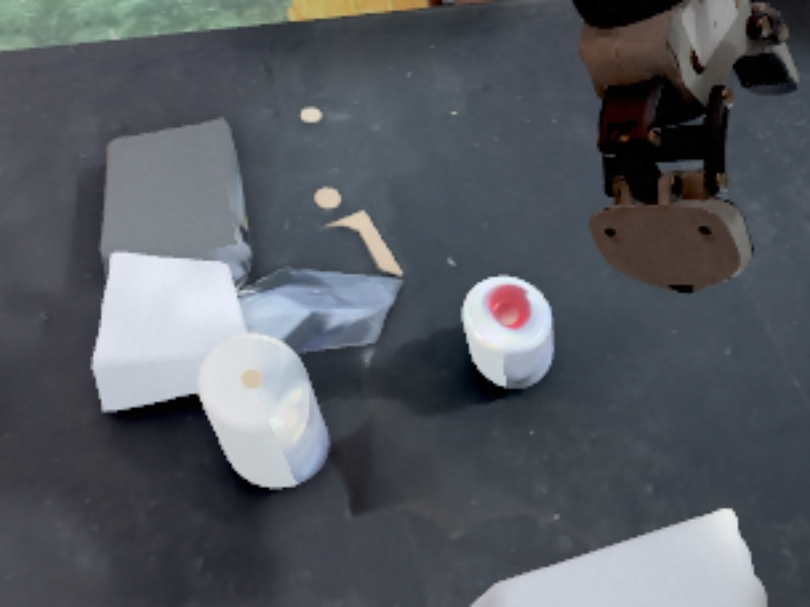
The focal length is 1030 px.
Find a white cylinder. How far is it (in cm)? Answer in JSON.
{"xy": [289, 421], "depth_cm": 54.7}
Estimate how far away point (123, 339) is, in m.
0.584
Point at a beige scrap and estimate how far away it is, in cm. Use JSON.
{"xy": [361, 227], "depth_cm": 70.0}
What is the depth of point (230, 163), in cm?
70.5
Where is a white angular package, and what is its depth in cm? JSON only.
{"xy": [134, 331], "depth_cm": 58.8}
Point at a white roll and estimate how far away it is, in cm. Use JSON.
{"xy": [494, 304], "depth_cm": 60.6}
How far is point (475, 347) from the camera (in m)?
0.606
